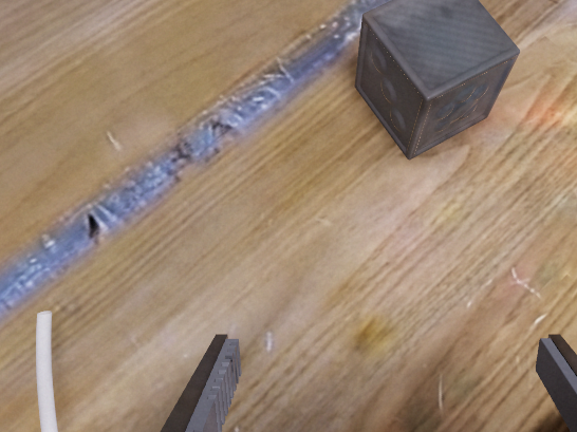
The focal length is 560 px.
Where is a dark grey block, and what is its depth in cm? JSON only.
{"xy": [433, 76], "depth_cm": 25.8}
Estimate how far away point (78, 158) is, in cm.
29.2
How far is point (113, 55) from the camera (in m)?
0.312
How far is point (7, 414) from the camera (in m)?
0.252
